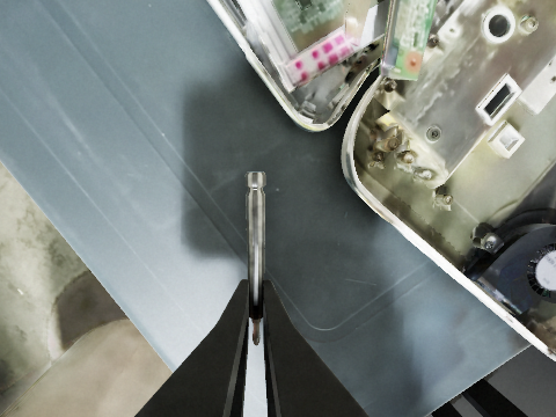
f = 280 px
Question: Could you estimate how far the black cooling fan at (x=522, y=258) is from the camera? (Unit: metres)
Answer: 0.151

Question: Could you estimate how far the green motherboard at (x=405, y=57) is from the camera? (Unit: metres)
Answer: 0.105

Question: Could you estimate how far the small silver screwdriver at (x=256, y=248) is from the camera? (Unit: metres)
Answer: 0.110

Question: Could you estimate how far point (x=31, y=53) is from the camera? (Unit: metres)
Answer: 0.131

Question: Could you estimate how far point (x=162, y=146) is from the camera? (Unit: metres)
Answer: 0.142

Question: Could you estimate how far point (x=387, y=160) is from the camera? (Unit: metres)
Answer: 0.143

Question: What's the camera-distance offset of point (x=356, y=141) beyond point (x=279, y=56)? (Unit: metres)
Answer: 0.025

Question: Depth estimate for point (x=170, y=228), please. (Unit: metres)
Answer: 0.147

